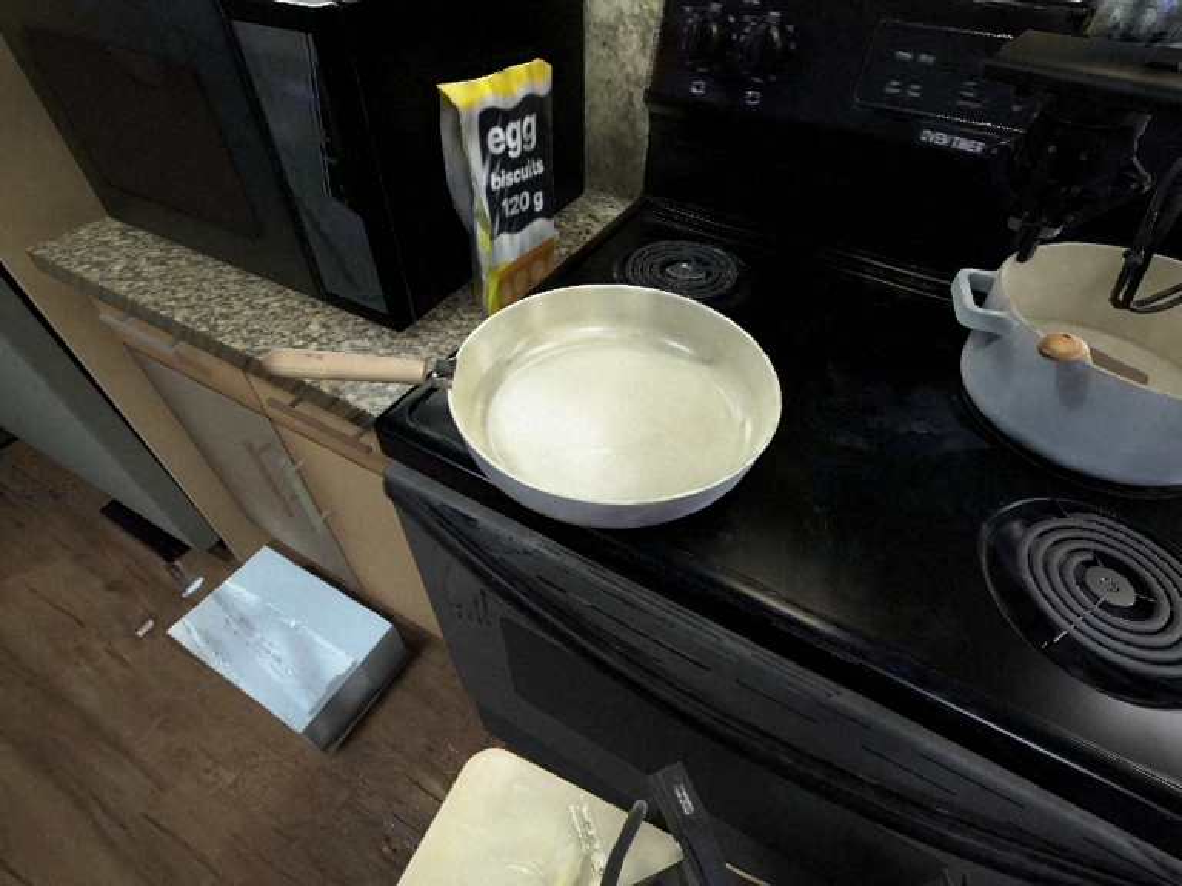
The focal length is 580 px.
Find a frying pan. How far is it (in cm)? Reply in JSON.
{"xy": [648, 449], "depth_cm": 52.4}
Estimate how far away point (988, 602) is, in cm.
43.8
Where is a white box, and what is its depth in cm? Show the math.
Position in the image: (327, 637)
Edges: (220, 584), (373, 700)
Apparent size = √((373 − 220)² + (700 − 584)²) = 192 px
True size ≈ 42.1 cm
Depth = focal length × true size ÷ apparent size = 580 × 42.1 ÷ 192 = 127.2 cm
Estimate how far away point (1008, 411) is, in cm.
52.5
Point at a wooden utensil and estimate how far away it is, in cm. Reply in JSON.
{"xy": [1065, 345], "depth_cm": 41.5}
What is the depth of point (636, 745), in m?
0.737
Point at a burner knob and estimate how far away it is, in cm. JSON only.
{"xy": [754, 54], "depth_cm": 66.9}
